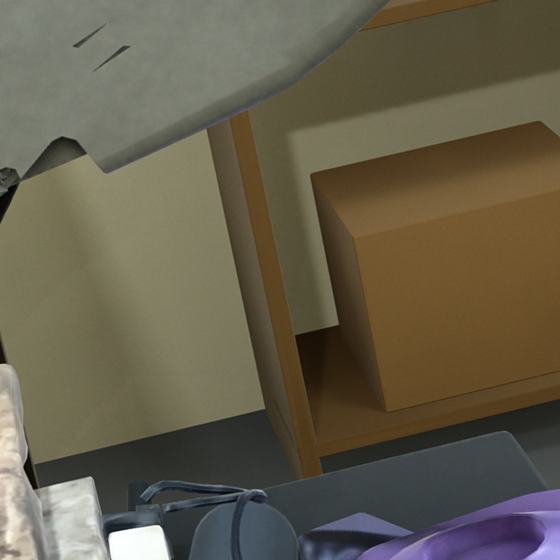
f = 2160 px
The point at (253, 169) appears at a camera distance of 8.1 ft.
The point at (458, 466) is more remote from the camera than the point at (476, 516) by 1.3 ft.
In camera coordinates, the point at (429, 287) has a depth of 8.4 ft.
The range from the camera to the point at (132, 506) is 4.3 ft.
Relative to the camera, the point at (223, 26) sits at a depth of 1.9 ft.
